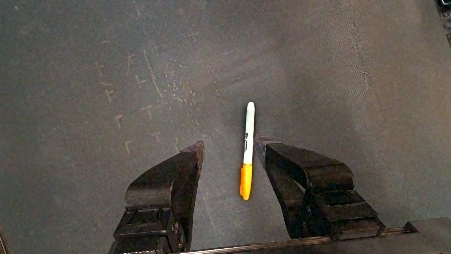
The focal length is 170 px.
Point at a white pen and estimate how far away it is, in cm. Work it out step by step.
Location: (247, 155)
Edge pixels: (247, 164), (250, 102)
Apparent size = sqrt((250 - 247)^2 + (164 - 102)^2) = 62 px
Real size: about 8.7 cm
Distance = focal length * real size / apparent size = 170 * 8.7 / 62 = 23.9 cm
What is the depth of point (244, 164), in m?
0.24
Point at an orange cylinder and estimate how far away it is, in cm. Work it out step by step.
Location: (246, 170)
Edge pixels: (245, 199), (246, 164)
Apparent size = sqrt((246 - 245)^2 + (199 - 164)^2) = 35 px
Real size: about 5.1 cm
Distance = focal length * real size / apparent size = 170 * 5.1 / 35 = 24.8 cm
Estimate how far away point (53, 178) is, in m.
0.27
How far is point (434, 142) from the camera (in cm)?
22.8
